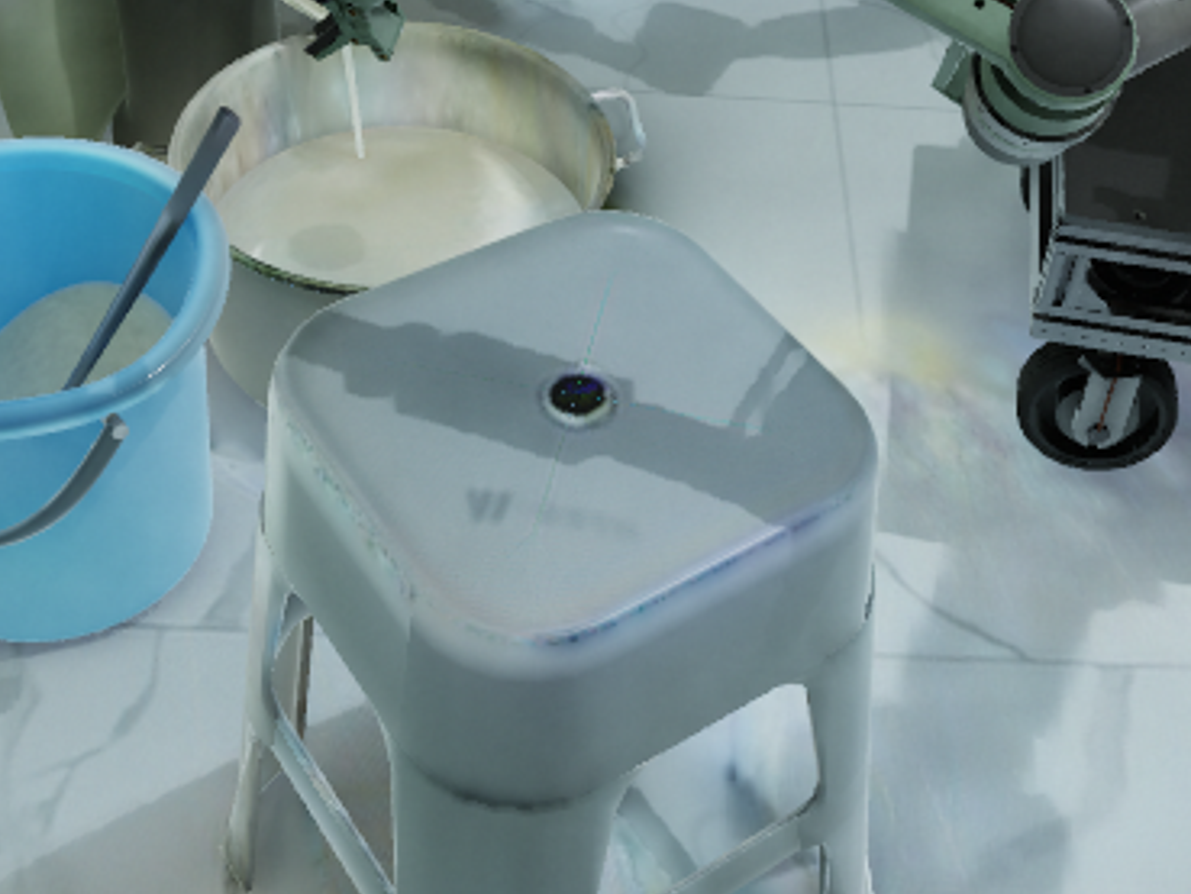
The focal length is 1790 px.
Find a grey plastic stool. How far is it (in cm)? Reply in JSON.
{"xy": [524, 456], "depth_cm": 99.1}
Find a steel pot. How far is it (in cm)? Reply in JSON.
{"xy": [447, 59], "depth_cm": 185.6}
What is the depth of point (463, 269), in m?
1.108
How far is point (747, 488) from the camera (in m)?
0.991
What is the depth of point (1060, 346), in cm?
164.8
